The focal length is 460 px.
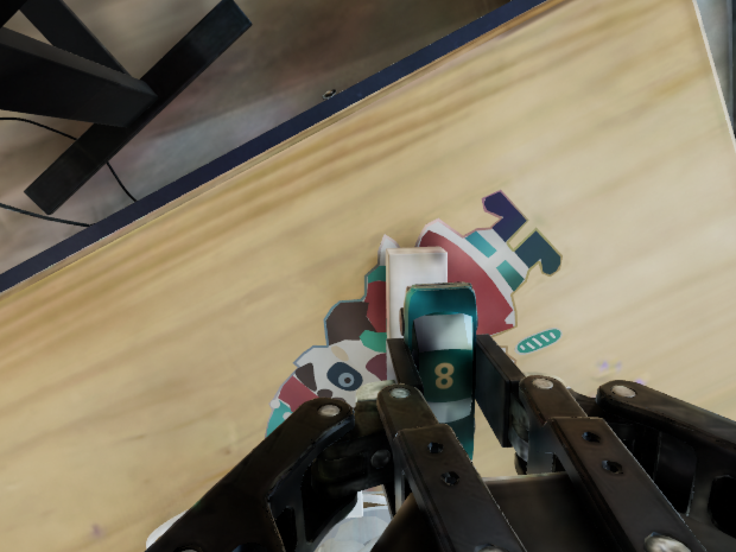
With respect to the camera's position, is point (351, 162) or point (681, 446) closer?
point (681, 446)

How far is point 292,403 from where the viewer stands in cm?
22.0

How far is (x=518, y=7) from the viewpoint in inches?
26.69

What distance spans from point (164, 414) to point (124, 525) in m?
0.066

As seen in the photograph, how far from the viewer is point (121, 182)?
3.573ft

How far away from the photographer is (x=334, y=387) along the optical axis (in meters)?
0.219

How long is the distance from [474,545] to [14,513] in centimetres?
25.8

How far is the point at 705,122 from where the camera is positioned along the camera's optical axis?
19.9 centimetres

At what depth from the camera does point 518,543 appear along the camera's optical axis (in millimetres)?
68

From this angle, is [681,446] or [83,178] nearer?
[681,446]

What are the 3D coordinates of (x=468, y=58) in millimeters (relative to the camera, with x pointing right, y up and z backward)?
(40, 88, -187)

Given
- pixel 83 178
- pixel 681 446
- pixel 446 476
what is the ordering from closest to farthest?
pixel 446 476, pixel 681 446, pixel 83 178

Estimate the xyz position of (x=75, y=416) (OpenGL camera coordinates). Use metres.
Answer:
(-0.136, -0.065, -0.216)

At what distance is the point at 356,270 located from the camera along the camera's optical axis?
0.206m

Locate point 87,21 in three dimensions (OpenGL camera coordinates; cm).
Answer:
(-60.8, 55.0, -100.5)

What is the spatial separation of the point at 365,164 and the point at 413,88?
36mm

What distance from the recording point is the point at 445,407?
0.156 meters

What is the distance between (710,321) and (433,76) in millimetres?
174

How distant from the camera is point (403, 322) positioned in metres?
0.156

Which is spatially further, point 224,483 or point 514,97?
point 514,97

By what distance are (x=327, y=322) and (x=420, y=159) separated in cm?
8.3

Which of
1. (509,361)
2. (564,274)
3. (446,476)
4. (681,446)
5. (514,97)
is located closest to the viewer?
(446,476)

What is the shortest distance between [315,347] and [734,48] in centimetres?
89.2
